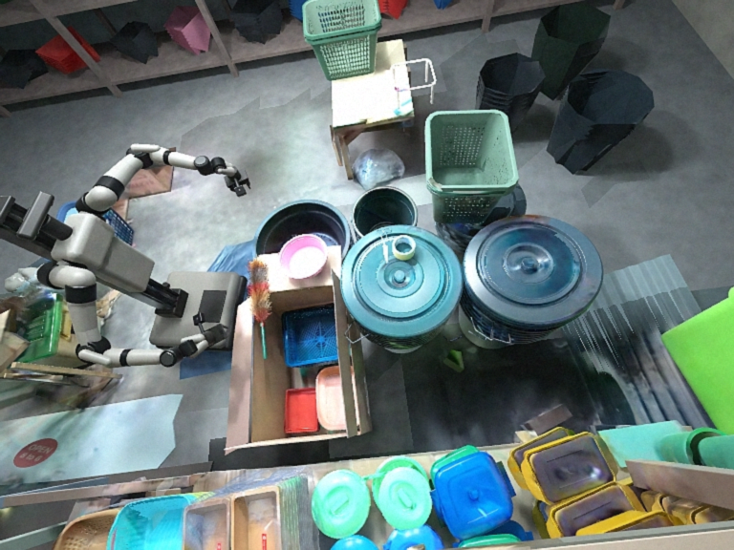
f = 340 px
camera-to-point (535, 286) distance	1.29 meters
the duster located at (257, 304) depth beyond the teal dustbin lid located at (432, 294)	0.24 meters
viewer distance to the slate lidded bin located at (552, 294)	1.25 meters
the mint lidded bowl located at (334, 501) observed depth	1.13 meters
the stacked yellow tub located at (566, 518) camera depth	0.91 meters
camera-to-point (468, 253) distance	1.43 meters
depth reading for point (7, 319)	1.67 meters
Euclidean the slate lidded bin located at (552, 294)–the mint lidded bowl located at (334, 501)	1.05 meters
